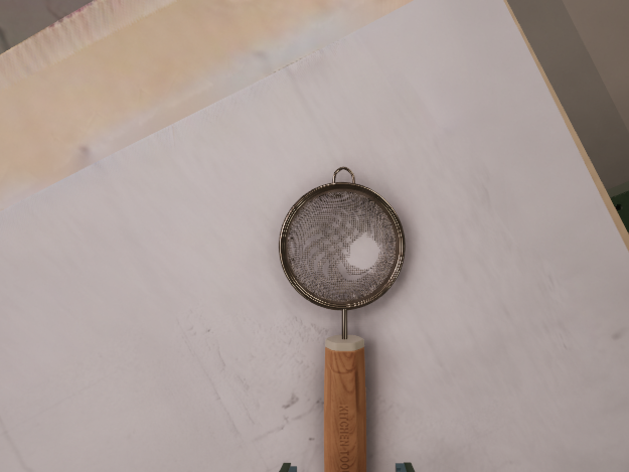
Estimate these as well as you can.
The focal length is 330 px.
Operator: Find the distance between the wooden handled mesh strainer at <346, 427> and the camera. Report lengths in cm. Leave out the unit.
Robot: 16.4
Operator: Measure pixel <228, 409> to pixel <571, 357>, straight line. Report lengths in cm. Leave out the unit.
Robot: 20.1
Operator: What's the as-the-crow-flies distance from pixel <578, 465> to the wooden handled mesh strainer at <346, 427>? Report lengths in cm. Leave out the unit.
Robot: 13.6
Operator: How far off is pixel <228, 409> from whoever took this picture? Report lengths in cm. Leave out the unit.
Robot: 19.3
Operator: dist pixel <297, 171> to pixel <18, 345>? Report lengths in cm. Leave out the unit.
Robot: 19.8
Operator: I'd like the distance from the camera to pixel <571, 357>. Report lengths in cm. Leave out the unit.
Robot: 16.5
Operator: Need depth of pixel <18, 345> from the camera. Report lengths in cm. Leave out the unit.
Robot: 21.5
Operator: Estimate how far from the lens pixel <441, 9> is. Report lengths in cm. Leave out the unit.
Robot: 19.3
